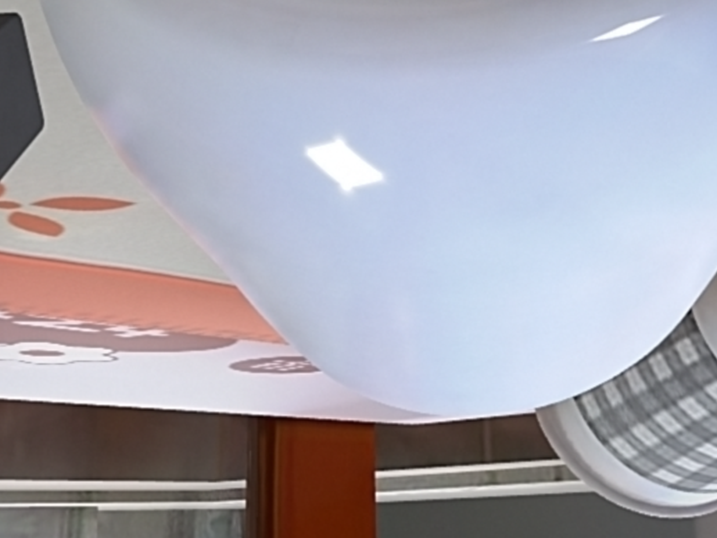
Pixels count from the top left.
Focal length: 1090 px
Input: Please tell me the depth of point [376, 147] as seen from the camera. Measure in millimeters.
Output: 60 millimeters.
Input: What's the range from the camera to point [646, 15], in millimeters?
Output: 53 millimeters or so.
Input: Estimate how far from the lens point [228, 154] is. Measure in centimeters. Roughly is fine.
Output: It's about 6 centimeters away.
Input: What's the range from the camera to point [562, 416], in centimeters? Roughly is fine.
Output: Point [562, 416] sits about 28 centimeters away.
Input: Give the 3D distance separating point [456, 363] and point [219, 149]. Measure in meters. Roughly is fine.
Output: Around 0.05 meters.
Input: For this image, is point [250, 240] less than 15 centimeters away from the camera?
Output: Yes.
